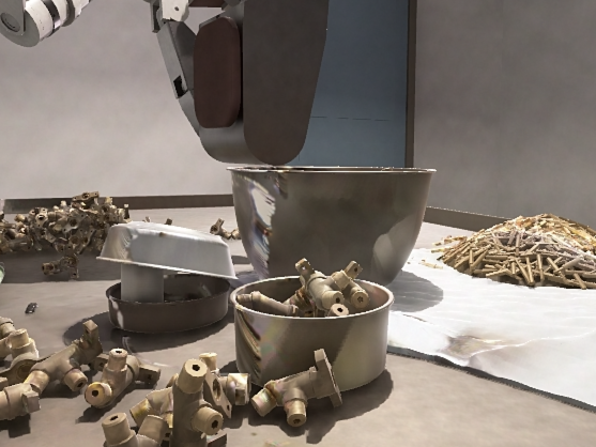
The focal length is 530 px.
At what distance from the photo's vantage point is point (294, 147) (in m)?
0.156

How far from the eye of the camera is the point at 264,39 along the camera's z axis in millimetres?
147

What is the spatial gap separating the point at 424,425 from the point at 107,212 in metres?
0.587

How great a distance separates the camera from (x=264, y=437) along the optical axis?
0.824 feet

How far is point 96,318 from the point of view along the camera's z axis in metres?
0.433

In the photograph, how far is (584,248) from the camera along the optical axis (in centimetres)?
52.1

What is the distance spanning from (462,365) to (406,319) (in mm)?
61

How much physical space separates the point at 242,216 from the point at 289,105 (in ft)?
1.102

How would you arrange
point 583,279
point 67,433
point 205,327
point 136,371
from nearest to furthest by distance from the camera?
point 67,433 → point 136,371 → point 205,327 → point 583,279

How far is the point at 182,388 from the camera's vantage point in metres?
0.227

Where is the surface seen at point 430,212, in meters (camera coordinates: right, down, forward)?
(0.263, -0.024, 1.027)

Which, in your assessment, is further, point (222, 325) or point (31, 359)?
point (222, 325)

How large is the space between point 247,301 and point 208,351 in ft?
0.190

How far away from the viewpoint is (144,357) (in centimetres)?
35.0

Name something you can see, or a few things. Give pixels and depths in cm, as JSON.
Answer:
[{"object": "deep metal cover", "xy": [161, 247], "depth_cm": 37.7}]

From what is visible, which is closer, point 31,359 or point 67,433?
point 67,433

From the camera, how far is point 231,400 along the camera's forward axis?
0.277 m

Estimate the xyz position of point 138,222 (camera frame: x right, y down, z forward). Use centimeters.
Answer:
(-11.6, -0.2, 39.7)
